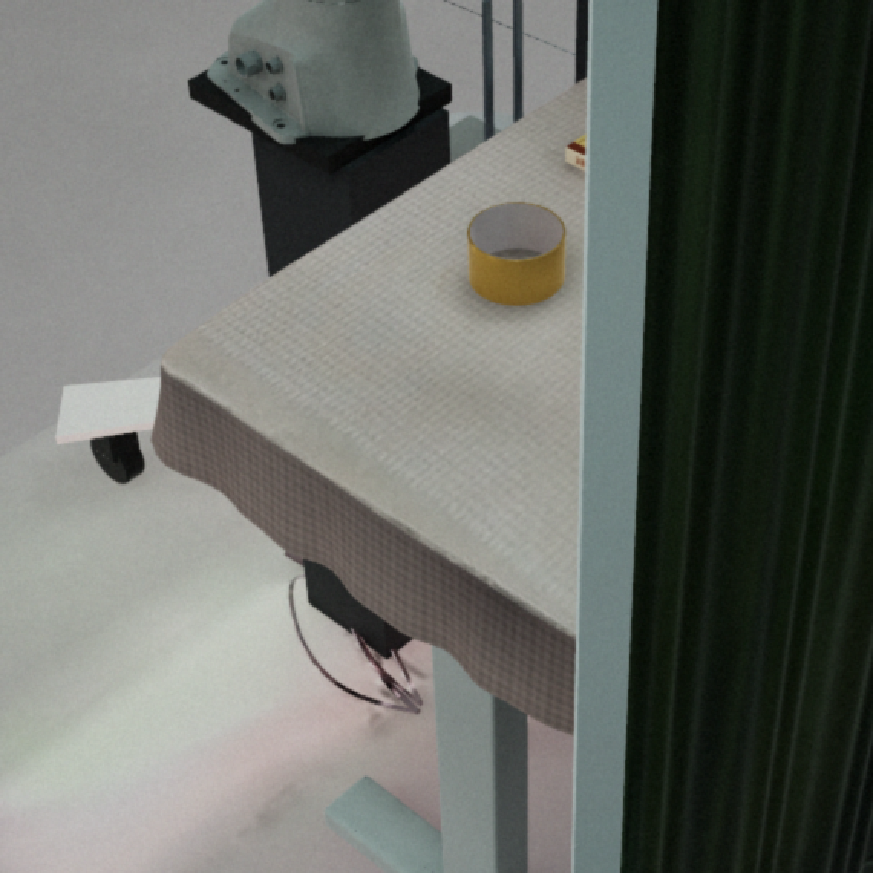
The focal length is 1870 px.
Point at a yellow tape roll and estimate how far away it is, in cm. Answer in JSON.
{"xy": [484, 233], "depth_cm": 167.4}
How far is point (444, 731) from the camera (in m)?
1.804
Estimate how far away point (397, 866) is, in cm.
204.7
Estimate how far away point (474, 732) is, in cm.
176.3
